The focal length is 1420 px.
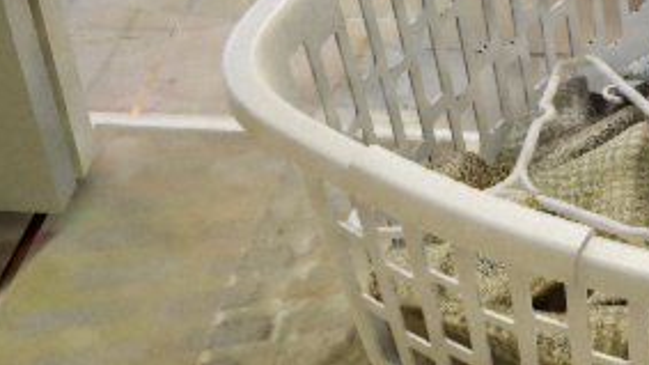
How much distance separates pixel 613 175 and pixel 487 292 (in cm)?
13.9

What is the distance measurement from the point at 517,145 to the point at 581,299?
0.369 meters

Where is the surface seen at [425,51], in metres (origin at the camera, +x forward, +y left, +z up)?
(1.221, -0.087, 0.112)

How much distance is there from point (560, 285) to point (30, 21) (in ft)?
1.392

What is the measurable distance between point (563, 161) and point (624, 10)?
20.9 centimetres

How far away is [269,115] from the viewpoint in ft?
2.413

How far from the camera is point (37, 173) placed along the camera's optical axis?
1053 millimetres

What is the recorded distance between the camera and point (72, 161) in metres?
1.099

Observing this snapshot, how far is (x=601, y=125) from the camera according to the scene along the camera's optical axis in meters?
0.999

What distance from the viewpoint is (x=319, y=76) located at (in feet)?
2.800

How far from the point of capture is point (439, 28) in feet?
3.184

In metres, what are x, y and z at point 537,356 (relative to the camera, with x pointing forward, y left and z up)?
(0.761, -0.115, -0.094)

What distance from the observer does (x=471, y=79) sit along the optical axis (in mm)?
1017

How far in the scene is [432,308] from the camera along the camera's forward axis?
791mm
